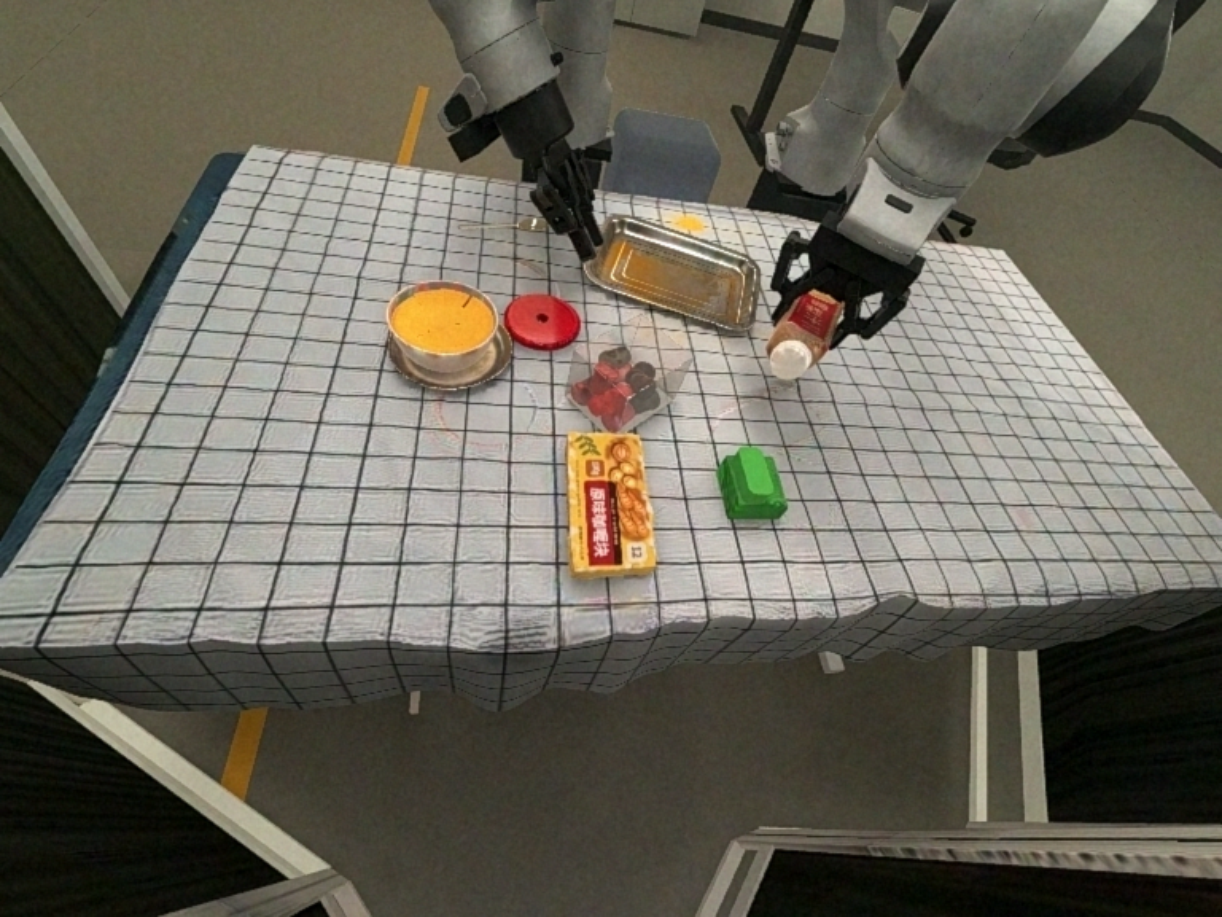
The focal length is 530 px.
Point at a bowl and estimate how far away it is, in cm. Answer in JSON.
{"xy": [447, 358], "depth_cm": 55.6}
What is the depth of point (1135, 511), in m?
0.724
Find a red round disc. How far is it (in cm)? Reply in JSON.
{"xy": [560, 320], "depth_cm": 68.1}
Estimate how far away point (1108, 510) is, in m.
0.715
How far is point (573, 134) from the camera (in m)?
0.920
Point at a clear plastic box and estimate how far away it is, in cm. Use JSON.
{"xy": [599, 381], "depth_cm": 56.3}
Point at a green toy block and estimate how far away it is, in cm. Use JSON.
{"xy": [748, 481], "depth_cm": 54.0}
